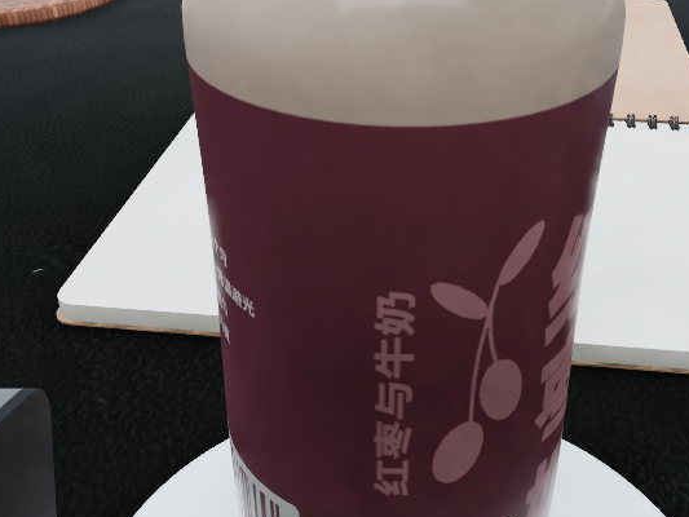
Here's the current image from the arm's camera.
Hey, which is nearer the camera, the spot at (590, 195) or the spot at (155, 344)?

the spot at (590, 195)

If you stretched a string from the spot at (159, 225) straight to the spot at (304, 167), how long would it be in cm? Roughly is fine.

about 21cm

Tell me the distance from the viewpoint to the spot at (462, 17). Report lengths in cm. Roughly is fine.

about 9cm

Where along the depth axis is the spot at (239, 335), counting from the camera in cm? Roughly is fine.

about 13cm

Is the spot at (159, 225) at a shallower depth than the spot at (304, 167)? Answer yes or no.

no

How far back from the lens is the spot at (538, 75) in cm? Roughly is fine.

about 9cm

